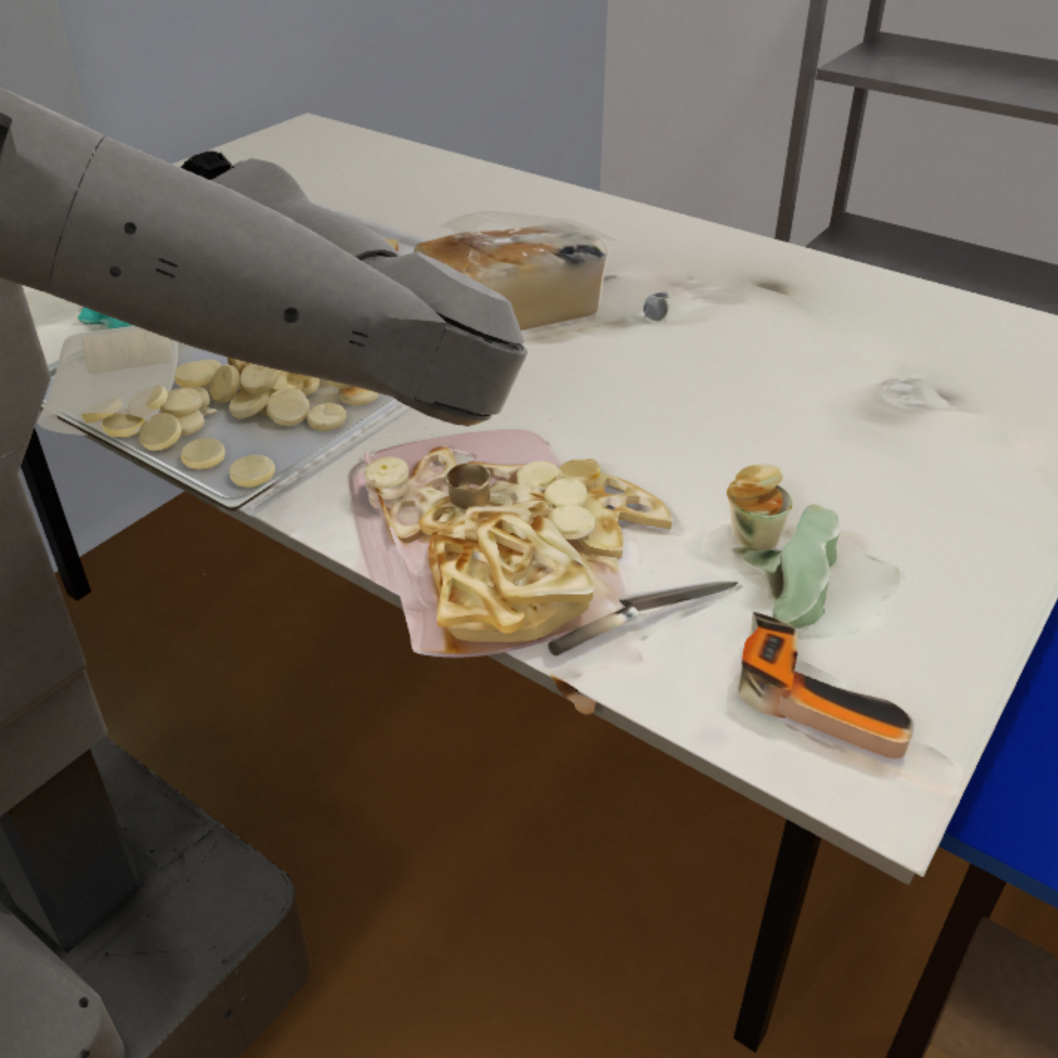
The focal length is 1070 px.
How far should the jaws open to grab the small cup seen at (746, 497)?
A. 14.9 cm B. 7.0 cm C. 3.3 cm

B

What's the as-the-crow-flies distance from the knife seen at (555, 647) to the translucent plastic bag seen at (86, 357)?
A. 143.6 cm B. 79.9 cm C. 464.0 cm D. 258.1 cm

B

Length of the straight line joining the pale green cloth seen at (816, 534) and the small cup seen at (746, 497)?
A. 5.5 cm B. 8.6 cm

B

